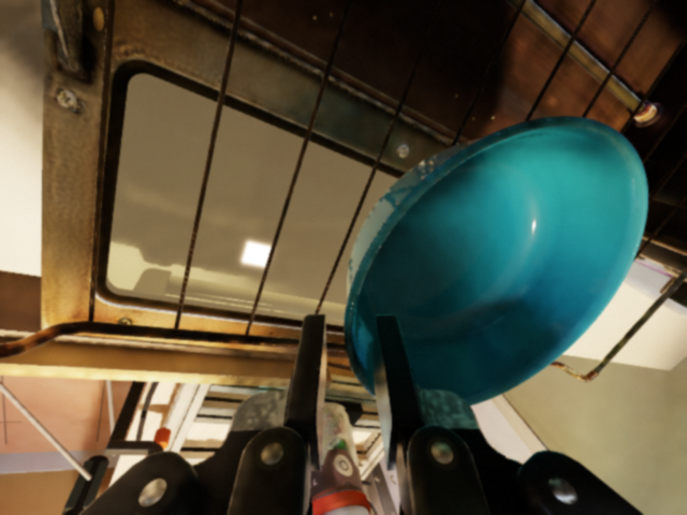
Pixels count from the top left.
- true distance the blue bowl located at (476, 271) to the oven wire rack located at (132, 329): 14.6 cm
- the blue bowl located at (476, 271) distance from lens: 14.2 cm
- the oven wire rack located at (132, 329) z-depth: 10.6 cm
- camera depth of the surface at (257, 495): 4.8 cm
